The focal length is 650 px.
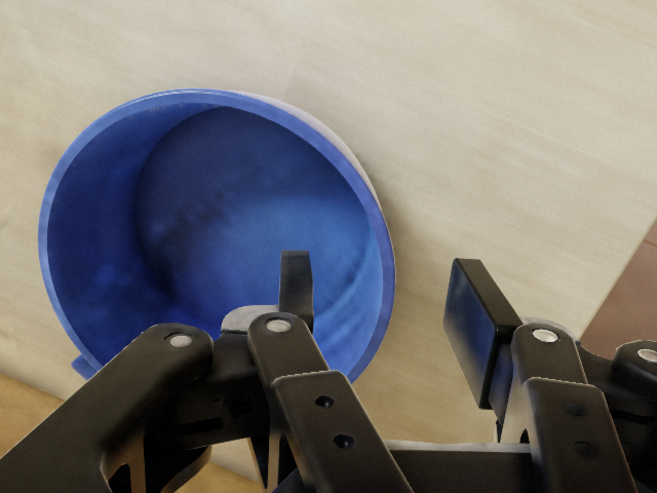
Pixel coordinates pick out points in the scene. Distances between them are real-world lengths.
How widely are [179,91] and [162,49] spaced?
0.186 ft

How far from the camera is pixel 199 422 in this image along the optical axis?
0.403 feet

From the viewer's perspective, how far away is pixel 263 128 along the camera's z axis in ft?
0.724

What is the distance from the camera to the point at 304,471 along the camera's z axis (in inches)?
3.45

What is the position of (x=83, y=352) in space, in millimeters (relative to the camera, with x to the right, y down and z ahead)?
(-79, 34, 207)

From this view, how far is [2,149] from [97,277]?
0.218ft

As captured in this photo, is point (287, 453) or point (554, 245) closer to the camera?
point (287, 453)

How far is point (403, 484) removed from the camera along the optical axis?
82mm

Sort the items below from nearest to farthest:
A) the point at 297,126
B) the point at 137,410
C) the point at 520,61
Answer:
the point at 137,410 < the point at 297,126 < the point at 520,61

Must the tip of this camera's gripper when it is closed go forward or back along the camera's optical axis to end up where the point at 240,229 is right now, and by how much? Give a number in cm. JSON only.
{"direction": "forward", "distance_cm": 6.1}

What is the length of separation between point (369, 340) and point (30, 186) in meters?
0.145

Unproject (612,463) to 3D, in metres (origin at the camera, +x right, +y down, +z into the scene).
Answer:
(0.039, 0.030, 0.089)

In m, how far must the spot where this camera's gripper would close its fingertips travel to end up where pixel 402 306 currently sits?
0.072

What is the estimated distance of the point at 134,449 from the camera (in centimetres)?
10.1

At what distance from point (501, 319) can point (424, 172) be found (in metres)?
0.094

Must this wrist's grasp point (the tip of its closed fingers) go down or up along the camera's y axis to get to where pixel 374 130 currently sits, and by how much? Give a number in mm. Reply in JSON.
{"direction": "up", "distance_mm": 50}

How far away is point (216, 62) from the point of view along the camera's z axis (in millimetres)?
219

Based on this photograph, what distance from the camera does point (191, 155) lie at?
227 mm

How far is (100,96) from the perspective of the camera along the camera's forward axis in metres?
0.228

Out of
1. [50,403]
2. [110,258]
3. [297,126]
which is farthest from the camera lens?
[50,403]

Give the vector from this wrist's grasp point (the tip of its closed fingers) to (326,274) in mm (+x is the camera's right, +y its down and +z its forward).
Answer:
(-13, 0, 64)

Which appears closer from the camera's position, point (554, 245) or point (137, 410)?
point (137, 410)

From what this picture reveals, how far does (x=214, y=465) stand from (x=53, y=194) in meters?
0.146

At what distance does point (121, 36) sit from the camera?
219 millimetres

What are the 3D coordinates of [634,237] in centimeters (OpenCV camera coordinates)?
(10.4, -0.3, 22.3)
